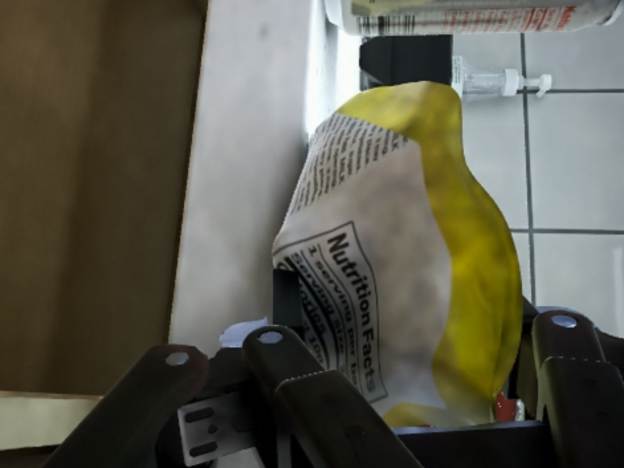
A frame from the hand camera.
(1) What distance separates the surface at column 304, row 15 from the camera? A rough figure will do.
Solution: 20 cm.
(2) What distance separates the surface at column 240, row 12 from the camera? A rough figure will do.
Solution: 21 cm.
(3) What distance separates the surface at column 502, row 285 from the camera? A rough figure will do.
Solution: 11 cm.
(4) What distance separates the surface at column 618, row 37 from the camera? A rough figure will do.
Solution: 87 cm.
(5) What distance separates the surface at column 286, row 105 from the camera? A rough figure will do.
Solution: 20 cm.
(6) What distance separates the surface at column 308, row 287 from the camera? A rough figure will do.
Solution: 16 cm.
